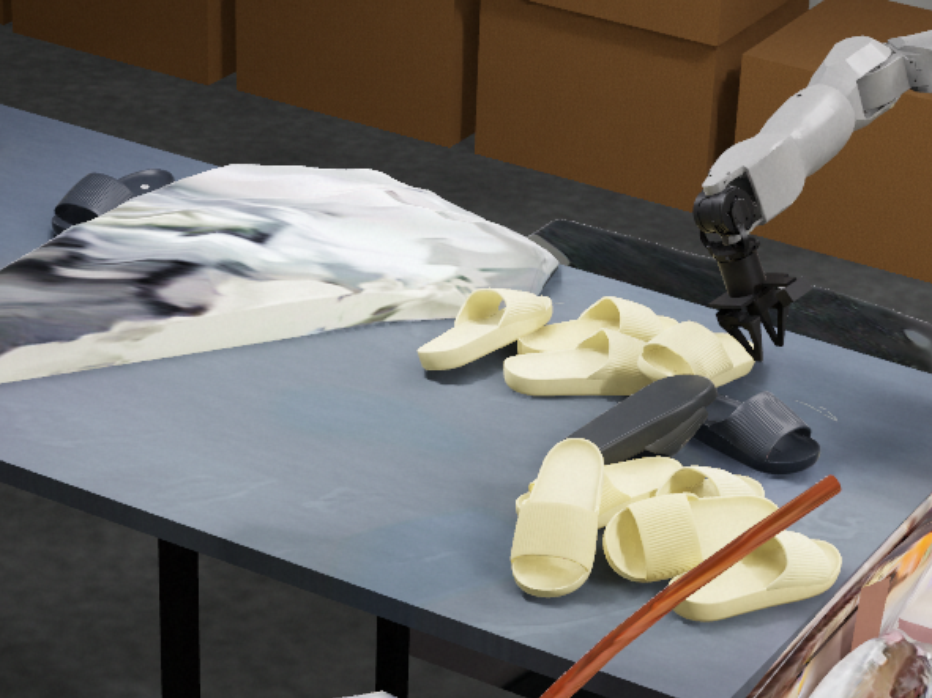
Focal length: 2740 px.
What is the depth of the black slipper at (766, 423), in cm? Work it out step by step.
Actual span ~ 10.7 cm
Opposite edges: (746, 465), (778, 399)
Span in pixels = sqrt((778 - 746)**2 + (465 - 399)**2) = 73 px
Depth = focal length * actual span / span in pixels = 2740 * 10.7 / 73 = 401.6 cm
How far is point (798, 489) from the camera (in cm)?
378.9
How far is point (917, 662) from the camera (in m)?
3.54
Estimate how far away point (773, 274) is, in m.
3.85
